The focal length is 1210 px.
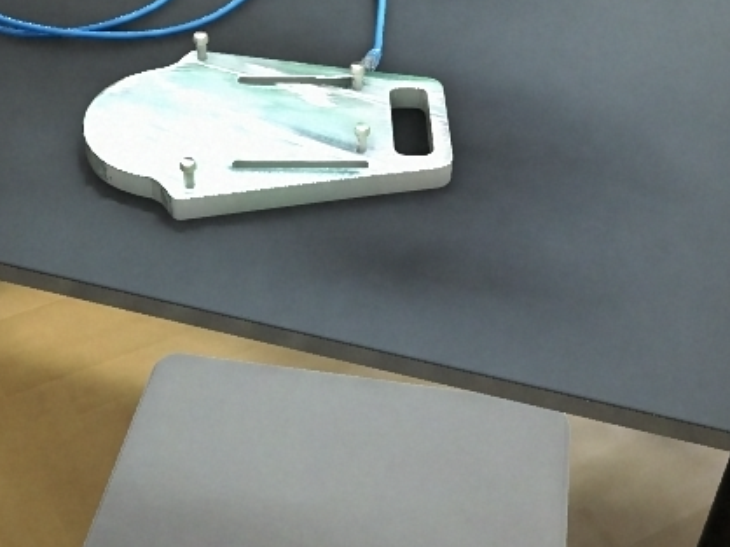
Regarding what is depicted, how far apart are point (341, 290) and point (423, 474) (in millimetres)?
323

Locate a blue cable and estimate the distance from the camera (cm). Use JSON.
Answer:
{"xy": [41, 30], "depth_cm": 103.4}

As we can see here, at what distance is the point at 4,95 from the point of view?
98.4 cm

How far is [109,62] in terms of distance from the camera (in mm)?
1024

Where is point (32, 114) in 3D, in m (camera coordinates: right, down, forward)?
(-0.266, -0.127, 0.966)

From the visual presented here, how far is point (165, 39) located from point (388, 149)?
10.36 inches

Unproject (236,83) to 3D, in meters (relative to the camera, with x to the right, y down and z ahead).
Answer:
(-0.103, -0.153, 0.966)

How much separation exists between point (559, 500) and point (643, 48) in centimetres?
41.2

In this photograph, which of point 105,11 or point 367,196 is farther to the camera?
point 105,11

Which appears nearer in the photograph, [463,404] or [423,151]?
[423,151]

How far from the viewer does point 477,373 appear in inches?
30.60

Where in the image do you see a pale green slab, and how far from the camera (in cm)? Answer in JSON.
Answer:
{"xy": [226, 107], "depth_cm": 94.2}

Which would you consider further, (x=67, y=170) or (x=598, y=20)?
(x=598, y=20)

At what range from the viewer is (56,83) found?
3.278 ft

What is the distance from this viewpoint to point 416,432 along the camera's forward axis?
3.705ft

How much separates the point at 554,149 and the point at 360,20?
24.1 centimetres

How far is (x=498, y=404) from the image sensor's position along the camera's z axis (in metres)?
1.157

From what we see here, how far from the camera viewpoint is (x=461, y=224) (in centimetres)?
88.3

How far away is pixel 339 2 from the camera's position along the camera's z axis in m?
1.105
